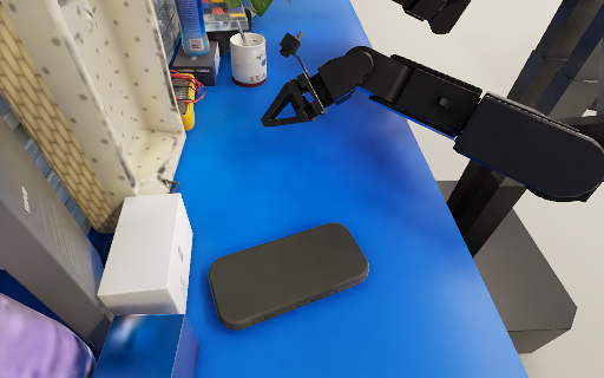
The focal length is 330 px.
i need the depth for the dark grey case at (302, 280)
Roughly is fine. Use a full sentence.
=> As far as I can tell, the dark grey case at (302, 280) is 0.43 m from the camera.
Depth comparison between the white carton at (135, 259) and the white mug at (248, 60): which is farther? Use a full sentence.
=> As for the white carton at (135, 259) and the white mug at (248, 60), the farther away is the white mug.
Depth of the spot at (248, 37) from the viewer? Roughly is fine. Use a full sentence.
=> The range from the camera to the spot at (248, 37) is 0.80 m.
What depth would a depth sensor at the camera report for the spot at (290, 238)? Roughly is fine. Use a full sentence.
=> The camera depth at the spot at (290, 238) is 0.48 m.
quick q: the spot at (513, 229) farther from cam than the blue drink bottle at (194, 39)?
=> yes
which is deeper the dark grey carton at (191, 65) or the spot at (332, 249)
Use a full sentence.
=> When the dark grey carton at (191, 65) and the spot at (332, 249) are compared by camera distance, the farther is the dark grey carton at (191, 65).
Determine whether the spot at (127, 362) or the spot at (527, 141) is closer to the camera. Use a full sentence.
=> Measured from the camera, the closer of the spot at (127, 362) and the spot at (527, 141) is the spot at (127, 362).
